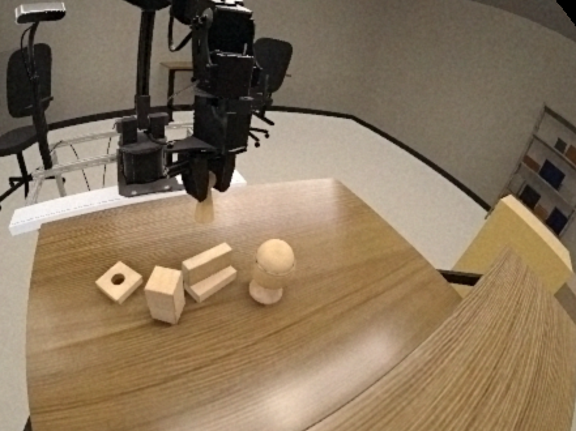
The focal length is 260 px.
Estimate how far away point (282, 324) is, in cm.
29.2
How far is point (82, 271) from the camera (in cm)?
28.7
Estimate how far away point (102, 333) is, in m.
0.235
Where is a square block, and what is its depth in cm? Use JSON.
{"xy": [124, 291], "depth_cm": 27.0}
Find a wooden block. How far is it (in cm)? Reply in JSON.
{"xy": [209, 261], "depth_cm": 28.7}
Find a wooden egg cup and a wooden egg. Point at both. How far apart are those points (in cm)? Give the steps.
Wooden egg cup: pixel (269, 287), depth ≈ 28.4 cm
Wooden egg: pixel (273, 263), depth ≈ 26.6 cm
Gap across the image ≈ 2.9 cm
Depth gap = 28.4 - 26.6 = 1.8 cm
Distance = √(gap across the image² + depth gap²) = √(2.9² + 1.8²) = 3.4 cm
